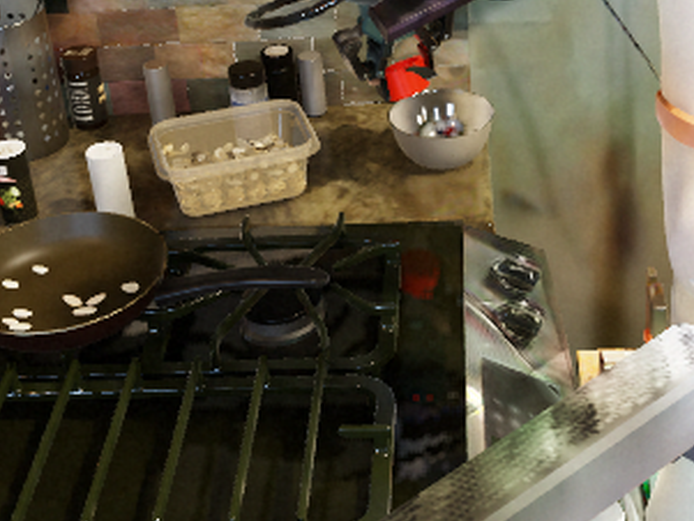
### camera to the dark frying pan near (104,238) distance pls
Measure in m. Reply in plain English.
The dark frying pan near (104,238) sits about 1.35 metres away.

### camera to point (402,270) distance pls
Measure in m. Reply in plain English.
Point (402,270) sits about 1.39 metres away.

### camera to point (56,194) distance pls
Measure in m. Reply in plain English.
Point (56,194) sits about 1.58 metres away.

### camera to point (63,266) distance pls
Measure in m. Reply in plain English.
Point (63,266) sits about 1.34 metres away.

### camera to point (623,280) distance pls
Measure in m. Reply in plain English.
Point (623,280) sits about 1.86 metres away.

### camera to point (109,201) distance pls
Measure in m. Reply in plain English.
Point (109,201) sits about 1.49 metres away.

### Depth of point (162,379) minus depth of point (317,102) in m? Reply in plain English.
Around -0.45 metres, I think.

